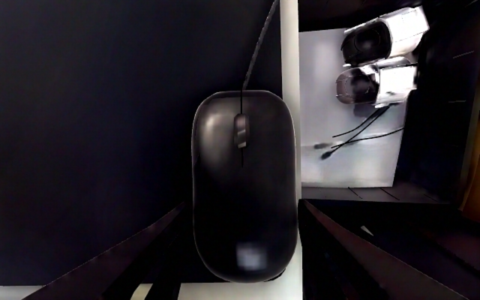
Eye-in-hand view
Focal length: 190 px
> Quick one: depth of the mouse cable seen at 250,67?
4.1 inches
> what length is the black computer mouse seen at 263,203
3.8 inches
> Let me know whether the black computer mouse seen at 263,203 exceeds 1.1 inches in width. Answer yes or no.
yes
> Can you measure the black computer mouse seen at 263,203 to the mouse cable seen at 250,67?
2.8 inches
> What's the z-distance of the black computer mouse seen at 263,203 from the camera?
3.3 inches
